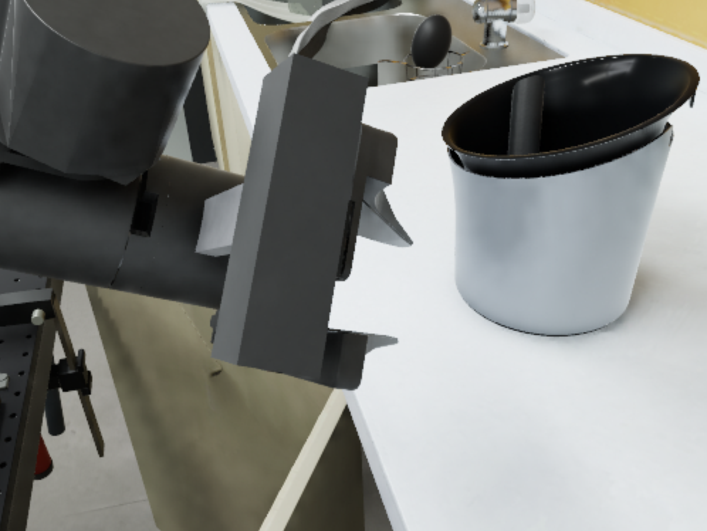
* **the long curved strip near column 366, row 2 camera distance:** 1514mm.
* **the black oval utensil near column 429, row 34 distance from lens:** 1175mm.
* **range to the pale translucent strip near column 261, row 6:** 1631mm.
